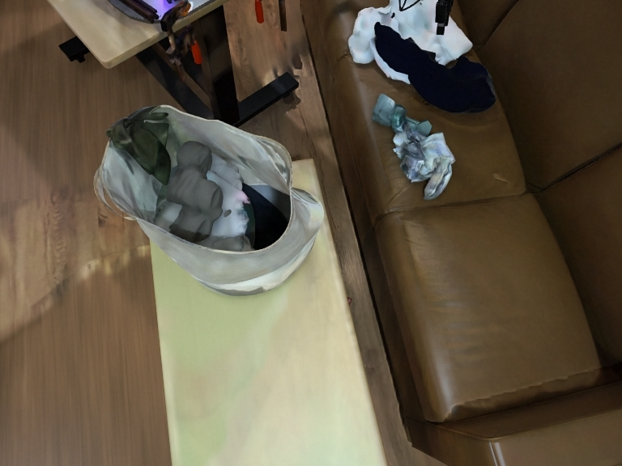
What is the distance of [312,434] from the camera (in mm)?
1043

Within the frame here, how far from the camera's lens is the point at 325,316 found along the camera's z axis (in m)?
1.140

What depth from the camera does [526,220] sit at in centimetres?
129.3

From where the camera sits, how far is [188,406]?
1043mm

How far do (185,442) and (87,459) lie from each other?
1.966 ft

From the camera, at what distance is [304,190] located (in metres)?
1.253

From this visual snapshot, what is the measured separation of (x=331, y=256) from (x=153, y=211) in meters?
0.481

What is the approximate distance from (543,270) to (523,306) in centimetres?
13.4

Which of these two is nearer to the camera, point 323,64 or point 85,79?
point 323,64

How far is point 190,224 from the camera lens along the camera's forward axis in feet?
3.174

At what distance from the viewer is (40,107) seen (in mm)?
1788

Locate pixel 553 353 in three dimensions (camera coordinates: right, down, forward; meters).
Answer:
(0.651, 0.325, 1.154)

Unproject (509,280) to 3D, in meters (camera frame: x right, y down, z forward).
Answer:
(0.553, 0.132, 1.196)

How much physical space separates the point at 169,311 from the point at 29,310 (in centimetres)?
74.6

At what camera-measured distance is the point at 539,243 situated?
1262mm

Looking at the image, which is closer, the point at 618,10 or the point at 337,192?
the point at 618,10

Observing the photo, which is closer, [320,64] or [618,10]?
[618,10]
